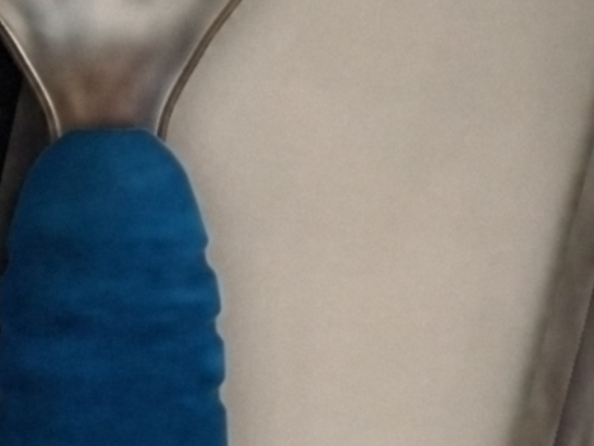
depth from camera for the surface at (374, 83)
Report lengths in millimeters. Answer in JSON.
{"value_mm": 129}
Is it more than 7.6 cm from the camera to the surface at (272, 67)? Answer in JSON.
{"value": true}
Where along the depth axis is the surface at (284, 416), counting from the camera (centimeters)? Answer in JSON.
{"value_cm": 13.3}
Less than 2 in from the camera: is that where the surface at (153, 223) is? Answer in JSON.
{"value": false}
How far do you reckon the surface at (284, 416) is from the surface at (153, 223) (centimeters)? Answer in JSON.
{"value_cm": 3.1}
